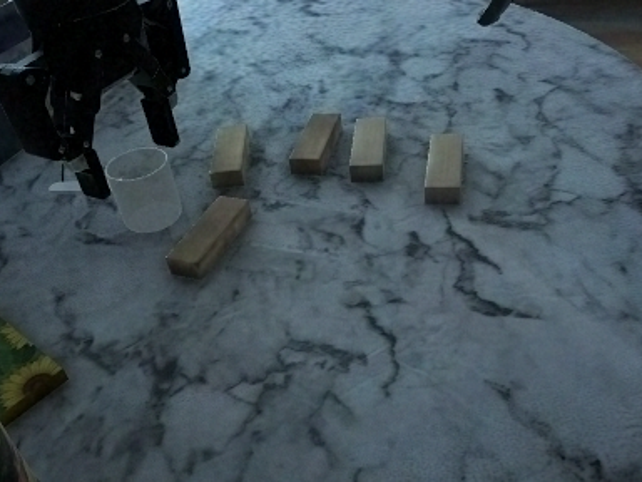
Straight-line distance, the wooden block located at (310, 156) to the translucent scoop located at (146, 206)?
The vector from the wooden block located at (310, 156) to the translucent scoop located at (146, 206) has a length of 13.2 cm.
which is nearer, the spot at pixel (377, 17) or the wooden block located at (310, 156)
Between the spot at pixel (377, 17) and the wooden block located at (310, 156), the one more in the foreground is the wooden block located at (310, 156).
Which is the more distant of the translucent scoop located at (146, 206) and the spot at pixel (127, 111)?
Between the translucent scoop located at (146, 206) and the spot at pixel (127, 111), the more distant from the lens is the spot at pixel (127, 111).
How far from the camera would you say the spot at pixel (325, 382) is?
Looking through the camera, the spot at pixel (325, 382) is about 39.2 cm away.
